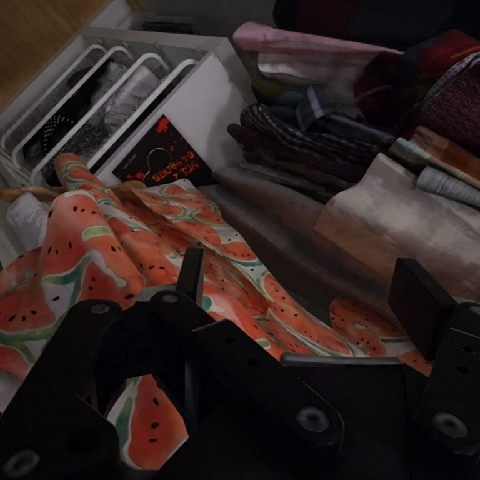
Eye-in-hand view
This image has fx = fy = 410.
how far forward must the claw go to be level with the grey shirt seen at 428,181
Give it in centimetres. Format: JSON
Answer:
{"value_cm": 25.5}
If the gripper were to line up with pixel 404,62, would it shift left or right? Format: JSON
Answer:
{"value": "right"}
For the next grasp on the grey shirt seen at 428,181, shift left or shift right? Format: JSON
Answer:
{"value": "right"}
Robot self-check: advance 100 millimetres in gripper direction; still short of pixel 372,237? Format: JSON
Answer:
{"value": true}
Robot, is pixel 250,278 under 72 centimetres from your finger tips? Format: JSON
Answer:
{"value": true}
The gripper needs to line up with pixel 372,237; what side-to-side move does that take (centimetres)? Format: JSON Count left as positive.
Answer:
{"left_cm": -12.6}
